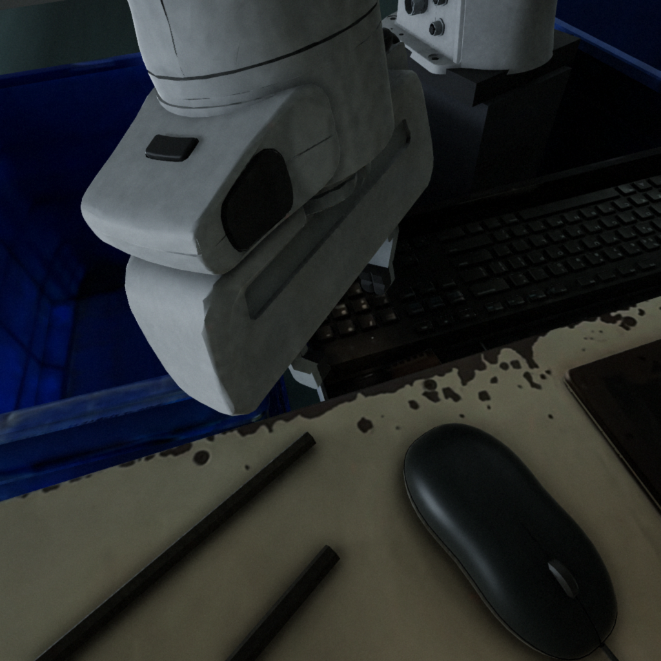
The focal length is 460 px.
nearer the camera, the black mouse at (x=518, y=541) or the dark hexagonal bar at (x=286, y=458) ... The black mouse
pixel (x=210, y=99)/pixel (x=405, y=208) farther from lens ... Pixel (x=405, y=208)
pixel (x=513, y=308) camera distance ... 41.5 cm
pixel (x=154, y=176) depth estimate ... 15.0 cm
